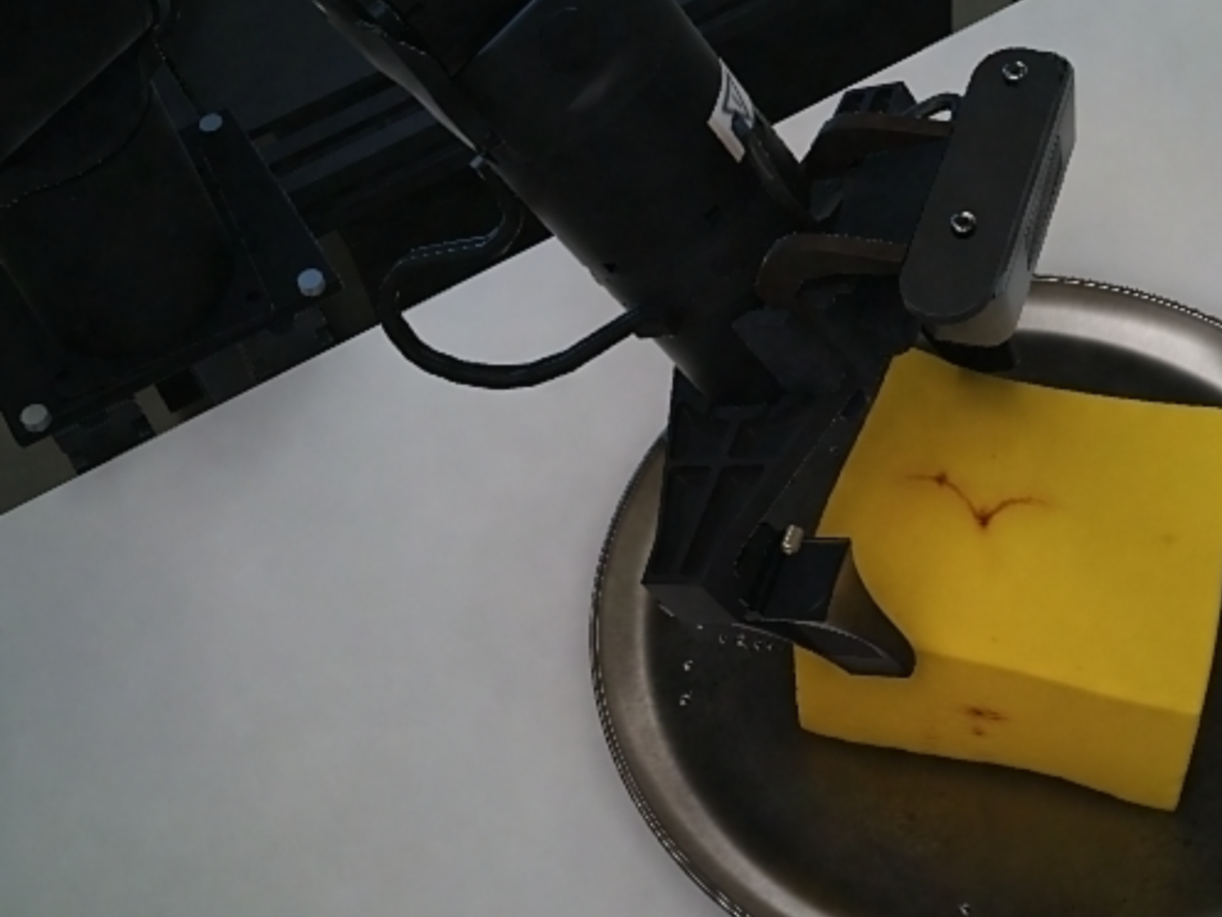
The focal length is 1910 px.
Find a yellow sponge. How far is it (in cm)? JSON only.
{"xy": [1107, 632], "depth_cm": 53.1}
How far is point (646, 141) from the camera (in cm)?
42.3
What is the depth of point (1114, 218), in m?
0.70
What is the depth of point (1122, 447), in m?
0.56
